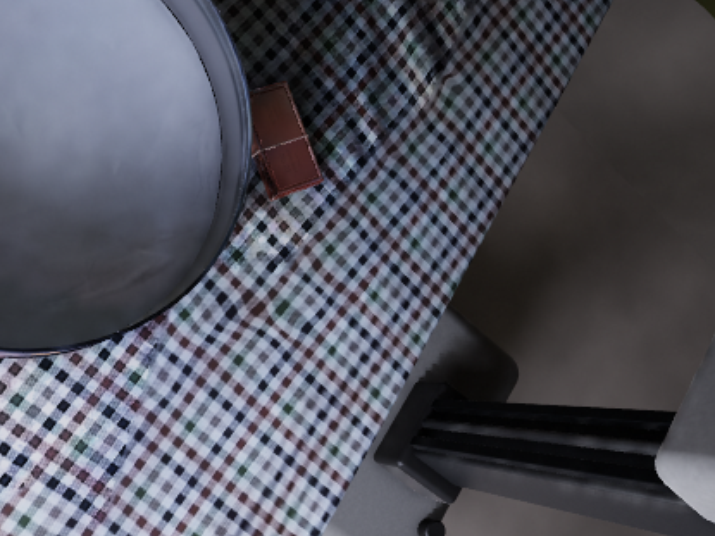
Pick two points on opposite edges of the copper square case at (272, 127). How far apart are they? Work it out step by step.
True size ≈ 7.7 cm
Endpoints: (258, 88), (297, 192)
Size in the image = sqrt((297 - 258)^2 + (192 - 88)^2) = 111 px
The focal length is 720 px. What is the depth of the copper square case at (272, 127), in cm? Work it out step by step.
Depth = focal length * true size / size in the image = 720 * 7.7 / 111 = 49.9 cm
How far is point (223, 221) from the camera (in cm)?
47.4
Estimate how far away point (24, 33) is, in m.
0.452
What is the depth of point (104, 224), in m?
0.474
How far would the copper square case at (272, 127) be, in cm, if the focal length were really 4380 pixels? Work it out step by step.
Depth = focal length * true size / size in the image = 4380 * 7.7 / 111 = 303.8 cm
